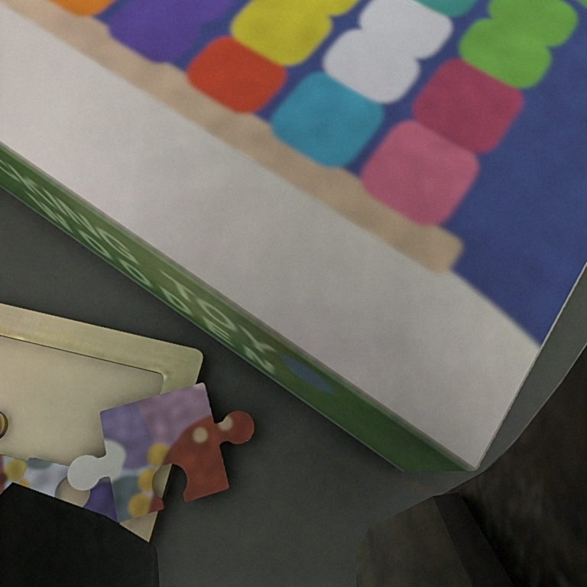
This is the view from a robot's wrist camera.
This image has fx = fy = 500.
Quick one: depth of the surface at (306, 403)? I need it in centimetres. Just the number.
14.7
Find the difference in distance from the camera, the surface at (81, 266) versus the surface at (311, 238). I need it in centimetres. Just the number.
5.7
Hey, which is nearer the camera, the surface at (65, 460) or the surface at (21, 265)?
surface at (65, 460)
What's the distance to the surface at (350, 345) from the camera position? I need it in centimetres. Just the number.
9.7
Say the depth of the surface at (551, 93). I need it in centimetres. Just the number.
11.9
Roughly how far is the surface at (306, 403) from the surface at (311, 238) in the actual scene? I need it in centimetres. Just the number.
6.1
